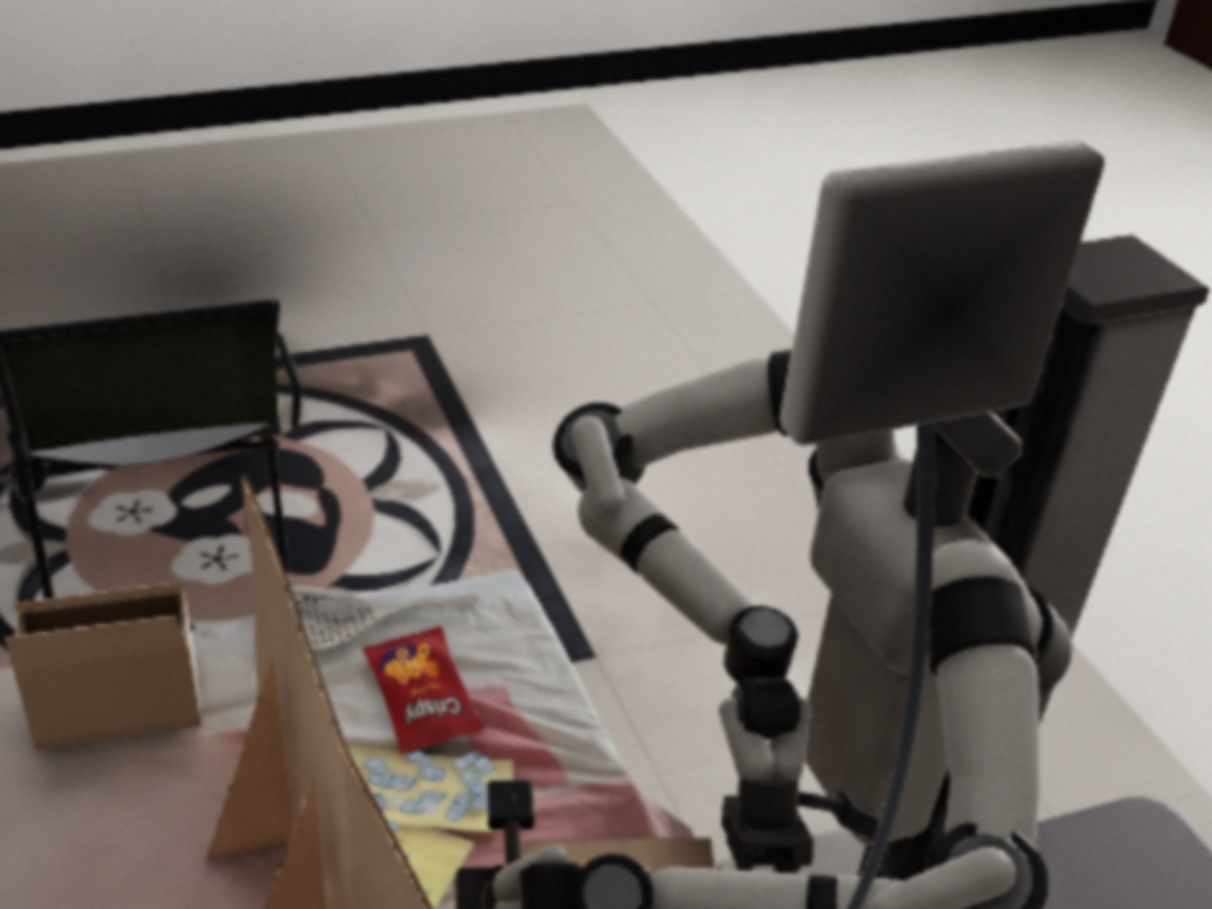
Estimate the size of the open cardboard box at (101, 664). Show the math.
Real size ≈ 21.1 cm
Edges: (15, 677), (195, 652)
Size in the image = sqrt((195 - 15)^2 + (677 - 652)^2) = 182 px
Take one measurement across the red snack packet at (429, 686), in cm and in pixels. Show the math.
Real size ≈ 10.2 cm
Edges: (385, 702), (459, 676)
Size in the image = sqrt((459 - 385)^2 + (702 - 676)^2) = 78 px
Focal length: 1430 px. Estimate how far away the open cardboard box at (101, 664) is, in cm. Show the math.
Depth = focal length * real size / size in the image = 1430 * 21.1 / 182 = 165.8 cm
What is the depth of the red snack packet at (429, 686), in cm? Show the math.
Depth = focal length * real size / size in the image = 1430 * 10.2 / 78 = 187.0 cm
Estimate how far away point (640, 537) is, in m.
1.422
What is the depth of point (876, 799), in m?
1.524
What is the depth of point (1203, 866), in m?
1.934
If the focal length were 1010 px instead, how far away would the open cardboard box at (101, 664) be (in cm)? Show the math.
Depth = focal length * real size / size in the image = 1010 * 21.1 / 182 = 117.1 cm
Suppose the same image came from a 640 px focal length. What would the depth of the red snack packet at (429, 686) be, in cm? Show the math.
Depth = focal length * real size / size in the image = 640 * 10.2 / 78 = 83.7 cm
